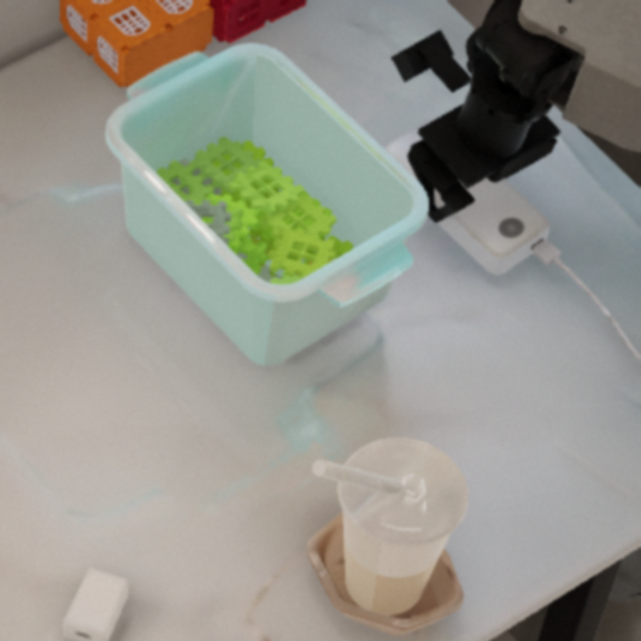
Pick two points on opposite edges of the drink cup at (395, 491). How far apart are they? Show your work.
Physical size ≈ 8.9 cm
Opposite edges: (342, 491), (462, 491)
Size in the image = 462 − 342 = 120 px
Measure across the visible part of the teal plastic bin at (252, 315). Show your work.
Physical size ≈ 26.9 cm
Opposite edges: (143, 78), (371, 307)
Size in the image = √((371 − 143)² + (307 − 78)²) = 323 px
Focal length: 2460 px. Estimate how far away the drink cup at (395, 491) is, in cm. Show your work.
Distance from the camera = focal length × physical size ÷ size in the image = 2460 × 8.9 ÷ 120 = 182.4 cm
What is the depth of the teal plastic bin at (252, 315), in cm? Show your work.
Distance from the camera = focal length × physical size ÷ size in the image = 2460 × 26.9 ÷ 323 = 204.9 cm
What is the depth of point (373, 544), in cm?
179.0
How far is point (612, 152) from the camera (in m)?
2.274
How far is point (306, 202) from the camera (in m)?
2.080
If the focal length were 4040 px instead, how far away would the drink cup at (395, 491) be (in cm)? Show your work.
Distance from the camera = focal length × physical size ÷ size in the image = 4040 × 8.9 ÷ 120 = 299.6 cm
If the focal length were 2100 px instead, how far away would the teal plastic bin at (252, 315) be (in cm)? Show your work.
Distance from the camera = focal length × physical size ÷ size in the image = 2100 × 26.9 ÷ 323 = 174.9 cm
